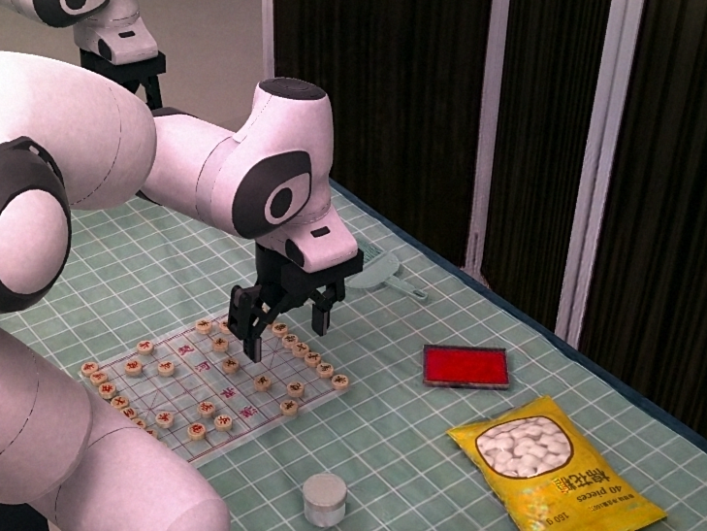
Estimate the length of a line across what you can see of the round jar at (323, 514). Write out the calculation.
Actual size ≈ 4.9 cm
Edge pixels: (304, 514), (344, 515)
Size in the image = sqrt((344 - 304)^2 + (515 - 514)^2) = 40 px
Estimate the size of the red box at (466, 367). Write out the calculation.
Actual size ≈ 12.7 cm
Edge pixels: (423, 365), (508, 369)
Size in the image = sqrt((508 - 423)^2 + (369 - 365)^2) = 85 px
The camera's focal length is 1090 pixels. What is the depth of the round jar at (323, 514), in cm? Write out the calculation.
Distance from the camera = focal length * actual size / size in the image = 1090 * 4.9 / 40 = 133.5 cm
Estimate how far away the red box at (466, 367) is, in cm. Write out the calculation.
Distance from the camera = focal length * actual size / size in the image = 1090 * 12.7 / 85 = 162.9 cm
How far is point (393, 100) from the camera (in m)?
2.345
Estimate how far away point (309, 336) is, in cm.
166.8
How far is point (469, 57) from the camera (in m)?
2.358
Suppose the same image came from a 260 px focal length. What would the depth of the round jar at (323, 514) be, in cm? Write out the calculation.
Distance from the camera = focal length * actual size / size in the image = 260 * 4.9 / 40 = 31.9 cm
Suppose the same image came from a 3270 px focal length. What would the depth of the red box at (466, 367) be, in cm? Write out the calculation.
Distance from the camera = focal length * actual size / size in the image = 3270 * 12.7 / 85 = 488.6 cm
